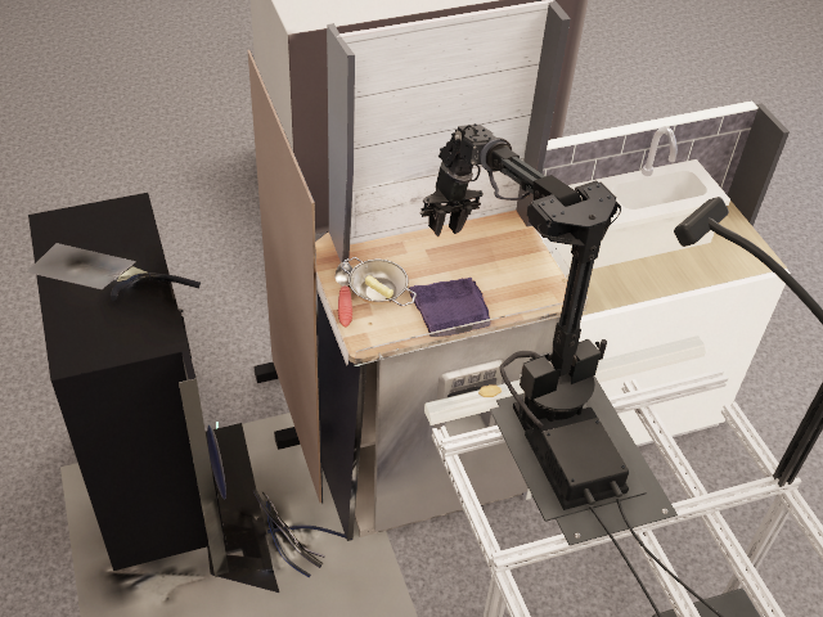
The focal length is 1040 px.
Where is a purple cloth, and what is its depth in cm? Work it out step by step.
Position in the image: (439, 300)
Opposite edges: (418, 310), (482, 295)
Size in pixels = √((482 - 418)² + (310 - 295)²) = 66 px
True size ≈ 10.7 cm
Distance = focal length × true size / size in pixels = 1040 × 10.7 / 66 = 168.6 cm
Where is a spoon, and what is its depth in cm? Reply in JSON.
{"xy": [340, 274], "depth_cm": 173.0}
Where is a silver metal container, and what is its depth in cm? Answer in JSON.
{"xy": [381, 269], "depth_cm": 172.1}
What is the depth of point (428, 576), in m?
2.02
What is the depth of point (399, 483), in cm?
194.5
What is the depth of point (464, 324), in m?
1.64
